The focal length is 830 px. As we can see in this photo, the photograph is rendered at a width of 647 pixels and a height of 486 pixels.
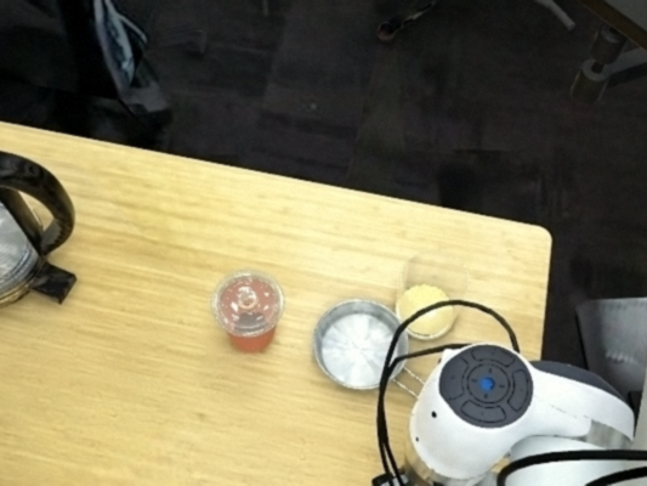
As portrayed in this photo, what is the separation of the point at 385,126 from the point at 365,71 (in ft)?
0.63

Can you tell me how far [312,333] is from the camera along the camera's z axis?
1.08 meters

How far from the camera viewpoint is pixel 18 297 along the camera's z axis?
1.08 meters

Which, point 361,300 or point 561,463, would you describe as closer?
point 561,463

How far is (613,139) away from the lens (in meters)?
2.16

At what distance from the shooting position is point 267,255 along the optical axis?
3.711ft

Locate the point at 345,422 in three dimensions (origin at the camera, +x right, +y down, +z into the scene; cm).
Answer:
(2.7, 22.1, 102.2)

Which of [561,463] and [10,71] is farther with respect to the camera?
[10,71]

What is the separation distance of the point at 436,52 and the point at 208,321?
143.3 centimetres

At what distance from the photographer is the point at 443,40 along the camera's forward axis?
2308 millimetres

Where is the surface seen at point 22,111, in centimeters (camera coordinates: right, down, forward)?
(-79.0, -34.6, 215.7)

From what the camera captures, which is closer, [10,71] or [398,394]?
[398,394]

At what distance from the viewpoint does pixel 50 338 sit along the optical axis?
41.92 inches

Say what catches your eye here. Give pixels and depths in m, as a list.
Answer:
- clear lid (237, 311): 0.998 m
- office chair (106, 46): 1.904 m
- clear cup (416, 270): 1.063 m

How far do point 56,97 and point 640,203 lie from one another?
4.837 ft

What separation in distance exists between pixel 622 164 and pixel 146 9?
124.3cm

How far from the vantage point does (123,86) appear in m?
1.87

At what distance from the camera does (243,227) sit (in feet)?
3.78
